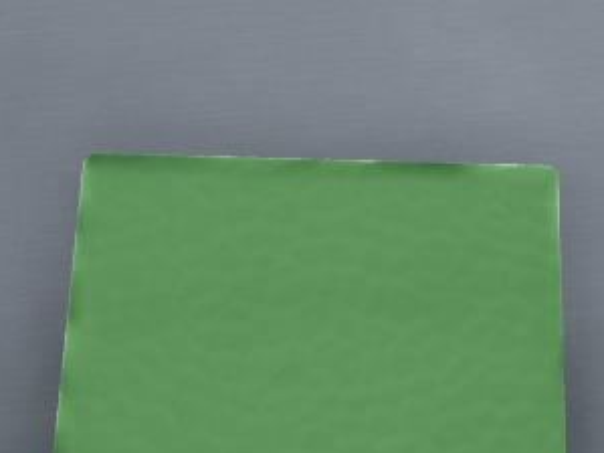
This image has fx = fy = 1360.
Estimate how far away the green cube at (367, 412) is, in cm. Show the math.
Real size: about 6.1 cm
Edges: (58, 409), (565, 415)
Size in pixels = sqrt((565 - 58)^2 + (415 - 409)^2) = 507 px
Distance from the camera = focal length * real size / size in pixels = 1360 * 6.1 / 507 = 16.4 cm
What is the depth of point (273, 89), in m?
0.24
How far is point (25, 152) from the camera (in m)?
0.24
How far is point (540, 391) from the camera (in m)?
0.17
